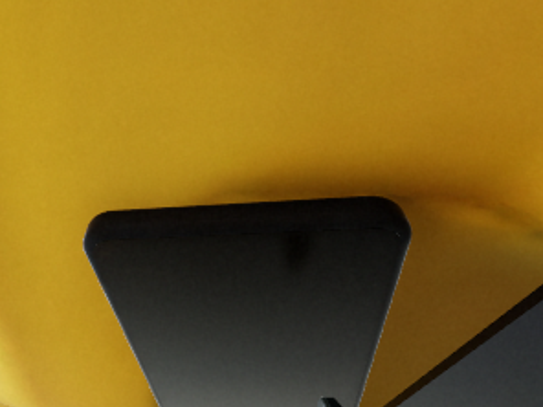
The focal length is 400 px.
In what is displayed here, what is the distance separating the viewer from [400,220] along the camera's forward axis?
0.099 meters

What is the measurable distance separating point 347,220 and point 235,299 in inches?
1.58

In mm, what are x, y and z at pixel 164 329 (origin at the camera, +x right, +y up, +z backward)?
(-36, -38, -125)

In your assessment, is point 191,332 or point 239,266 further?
point 191,332

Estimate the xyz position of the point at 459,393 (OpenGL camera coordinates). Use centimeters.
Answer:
(5.6, -6.0, -16.2)

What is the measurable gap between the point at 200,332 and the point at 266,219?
0.053 meters

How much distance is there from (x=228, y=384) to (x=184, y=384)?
16mm

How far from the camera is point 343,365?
149 mm

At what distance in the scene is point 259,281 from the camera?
0.361ft

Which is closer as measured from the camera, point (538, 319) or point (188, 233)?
point (188, 233)

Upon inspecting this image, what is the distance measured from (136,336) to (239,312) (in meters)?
0.036

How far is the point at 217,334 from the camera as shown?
129 mm

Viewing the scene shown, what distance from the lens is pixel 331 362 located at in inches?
5.76

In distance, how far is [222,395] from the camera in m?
0.163

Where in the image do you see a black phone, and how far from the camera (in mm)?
[292, 292], 115 mm

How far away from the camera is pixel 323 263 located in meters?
0.106

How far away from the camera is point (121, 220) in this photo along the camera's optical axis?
93mm
